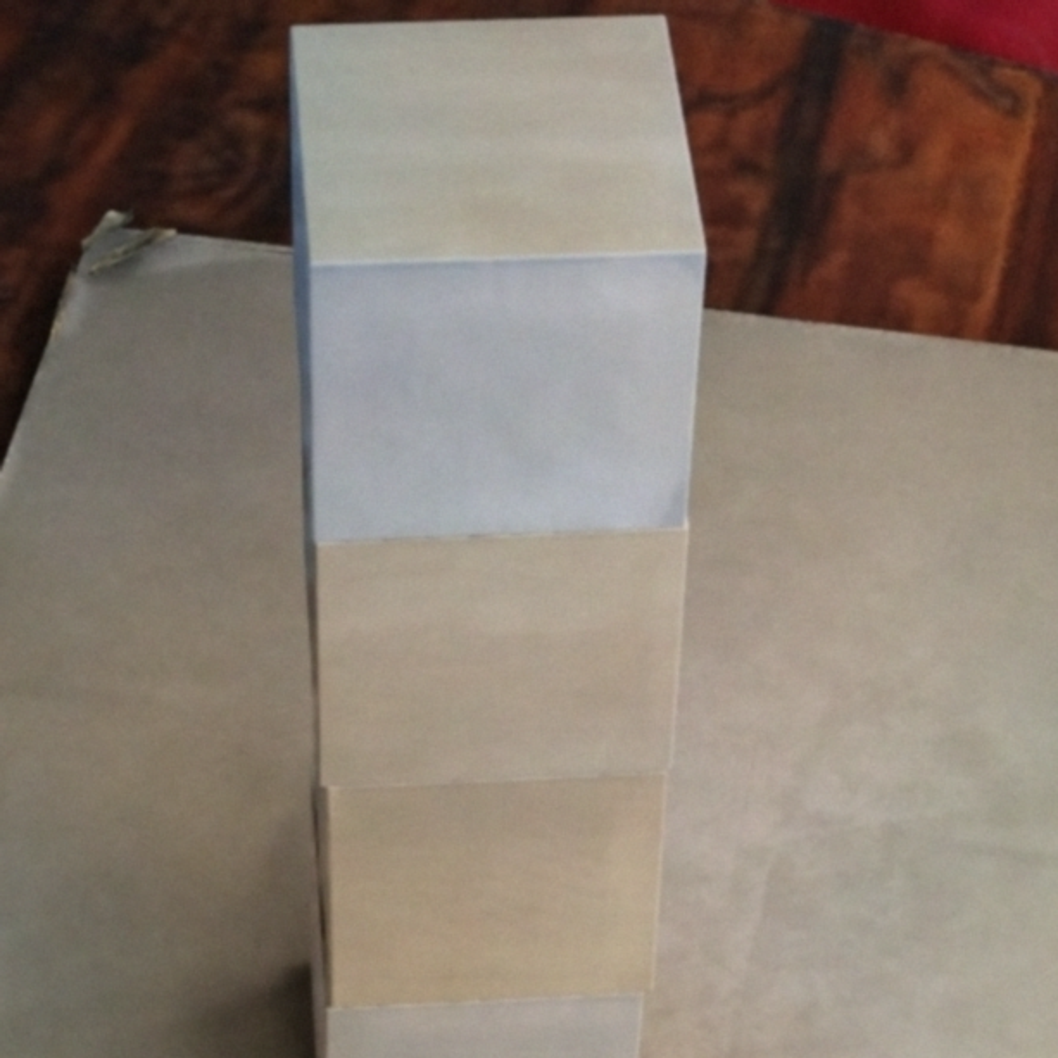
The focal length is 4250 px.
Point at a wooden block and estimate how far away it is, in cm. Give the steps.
Pixel: (551, 629)
Endpoints: (307, 592), (685, 584)
Apparent span = sqrt((685 - 307)^2 + (592 - 584)^2) = 378 px
Actual span ≈ 6.2 cm
Distance from the camera = focal length * actual span / apparent span = 4250 * 6.2 / 378 = 69.7 cm
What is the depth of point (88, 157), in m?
1.04
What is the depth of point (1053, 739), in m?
0.91
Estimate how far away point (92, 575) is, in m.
0.92
